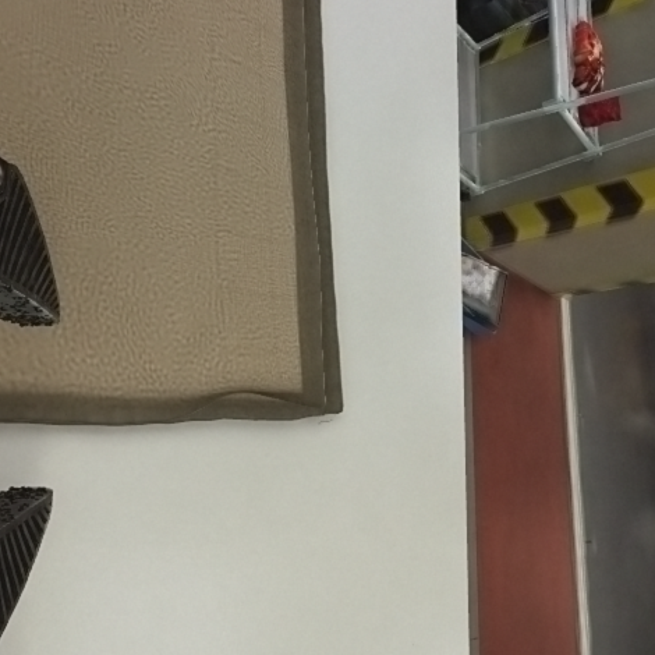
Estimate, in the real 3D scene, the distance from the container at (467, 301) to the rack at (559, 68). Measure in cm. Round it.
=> 68 cm
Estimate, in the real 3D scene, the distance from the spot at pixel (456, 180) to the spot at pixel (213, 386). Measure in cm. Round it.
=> 30 cm
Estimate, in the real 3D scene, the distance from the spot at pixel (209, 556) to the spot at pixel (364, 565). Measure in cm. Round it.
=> 11 cm
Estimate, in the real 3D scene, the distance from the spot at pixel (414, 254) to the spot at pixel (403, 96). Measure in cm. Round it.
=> 11 cm
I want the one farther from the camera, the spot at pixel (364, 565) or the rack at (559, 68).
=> the rack at (559, 68)
